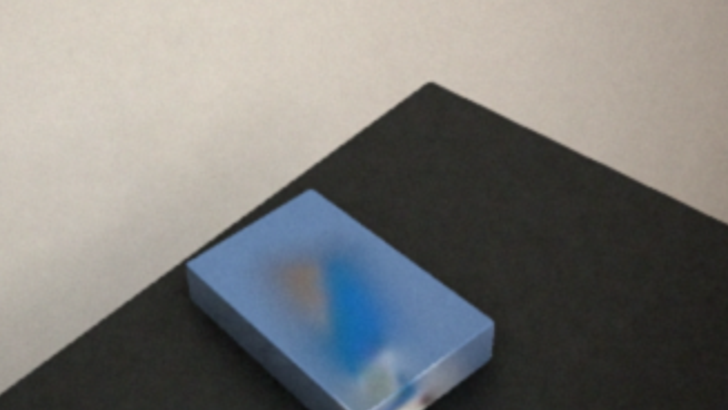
**Guess how far the blue carton at (352, 299) is from the lens. Tell me briefly.**
46.6 cm or so.

**Would you say the spot at pixel (424, 399) sits under 60 cm away from the camera? Reply YES or NO.**
YES

**depth from camera for the spot at pixel (143, 141)
Tell me briefly.**
55.8 cm.

